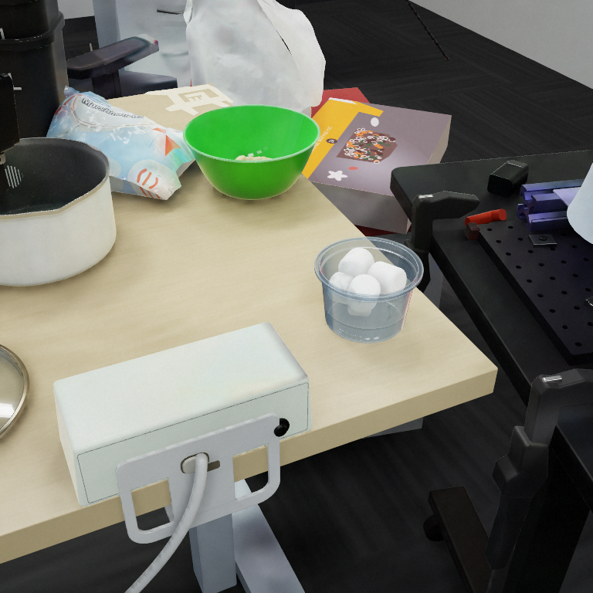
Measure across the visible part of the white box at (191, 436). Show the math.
Actual span ~ 17.7 cm
Edge pixels: (69, 471), (310, 403)
Span in the image = sqrt((310 - 69)**2 + (471 - 403)**2) = 250 px
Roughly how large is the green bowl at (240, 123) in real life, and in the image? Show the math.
Actual span ~ 13.4 cm
Edge pixels: (191, 152), (311, 152)
Span in the image = 311 - 191 = 120 px
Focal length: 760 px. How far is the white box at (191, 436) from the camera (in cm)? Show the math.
Distance from the camera = focal length * actual span / span in the image = 760 * 17.7 / 250 = 53.8 cm
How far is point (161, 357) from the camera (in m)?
0.573
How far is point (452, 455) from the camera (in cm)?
159.9
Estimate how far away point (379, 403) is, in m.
0.617
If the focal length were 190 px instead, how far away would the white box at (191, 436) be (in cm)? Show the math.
Distance from the camera = focal length * actual span / span in the image = 190 * 17.7 / 250 = 13.5 cm
